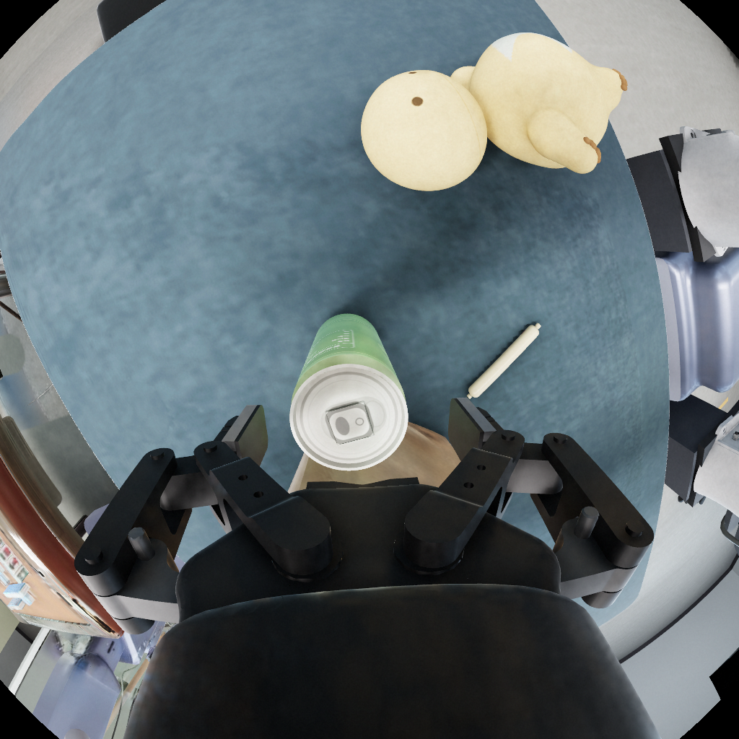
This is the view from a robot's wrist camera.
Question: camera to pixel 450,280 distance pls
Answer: 27.2 cm.

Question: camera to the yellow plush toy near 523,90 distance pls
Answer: 14.3 cm.

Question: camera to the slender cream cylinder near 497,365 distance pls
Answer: 28.7 cm.

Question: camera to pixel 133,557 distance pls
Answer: 5.7 cm.

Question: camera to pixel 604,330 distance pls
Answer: 29.6 cm.

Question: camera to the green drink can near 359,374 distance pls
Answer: 14.3 cm.

